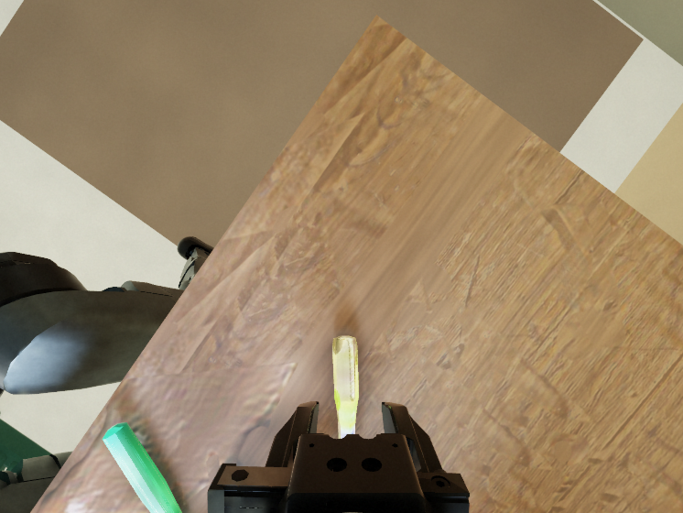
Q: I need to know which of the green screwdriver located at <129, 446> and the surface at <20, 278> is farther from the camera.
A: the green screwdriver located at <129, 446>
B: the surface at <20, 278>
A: B
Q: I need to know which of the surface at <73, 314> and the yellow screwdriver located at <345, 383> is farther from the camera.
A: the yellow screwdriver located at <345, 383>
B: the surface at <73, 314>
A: B
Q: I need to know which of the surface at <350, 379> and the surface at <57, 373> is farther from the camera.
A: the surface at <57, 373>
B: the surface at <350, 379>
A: A
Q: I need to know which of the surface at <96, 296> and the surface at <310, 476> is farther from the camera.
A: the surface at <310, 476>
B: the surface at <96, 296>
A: B
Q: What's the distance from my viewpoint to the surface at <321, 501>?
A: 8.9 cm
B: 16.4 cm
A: A
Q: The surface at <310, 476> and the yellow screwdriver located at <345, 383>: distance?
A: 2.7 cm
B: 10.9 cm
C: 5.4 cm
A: B
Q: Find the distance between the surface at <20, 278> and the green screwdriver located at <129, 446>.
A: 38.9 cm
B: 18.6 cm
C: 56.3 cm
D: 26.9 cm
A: B
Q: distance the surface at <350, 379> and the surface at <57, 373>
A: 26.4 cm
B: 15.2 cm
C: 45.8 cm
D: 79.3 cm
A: A
